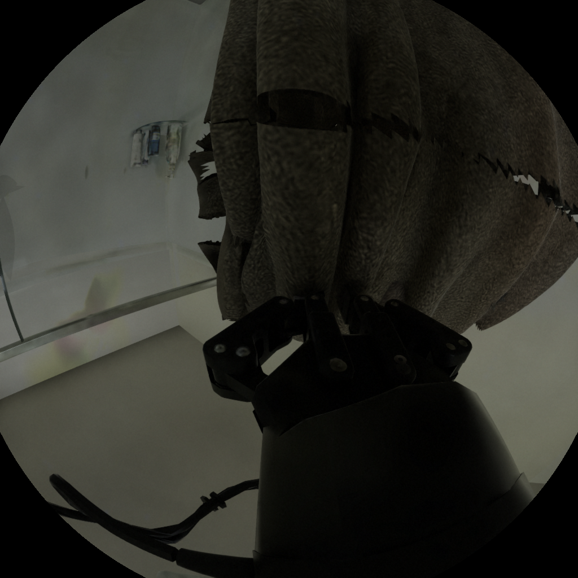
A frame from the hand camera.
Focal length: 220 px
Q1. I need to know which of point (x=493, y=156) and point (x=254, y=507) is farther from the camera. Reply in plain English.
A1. Point (x=254, y=507), it's more distant.

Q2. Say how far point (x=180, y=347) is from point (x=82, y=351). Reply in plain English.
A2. It's about 61.8 centimetres.

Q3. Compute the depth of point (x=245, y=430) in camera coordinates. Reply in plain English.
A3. I'd estimate 69.9 centimetres.

